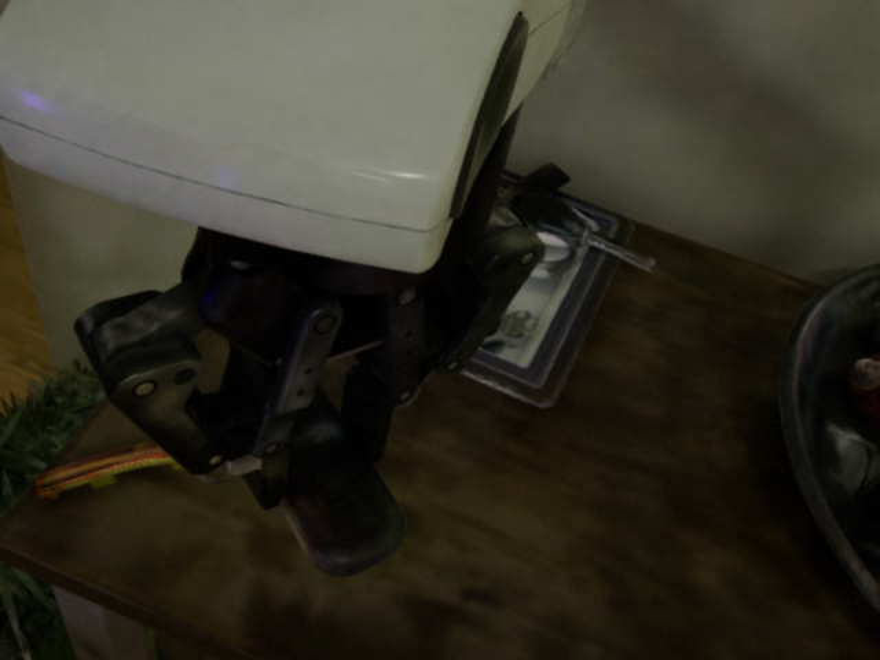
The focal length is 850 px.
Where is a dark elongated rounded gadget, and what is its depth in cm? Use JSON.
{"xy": [323, 519], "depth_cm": 28.5}
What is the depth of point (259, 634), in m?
0.32
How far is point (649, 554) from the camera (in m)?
0.38
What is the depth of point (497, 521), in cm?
37.5
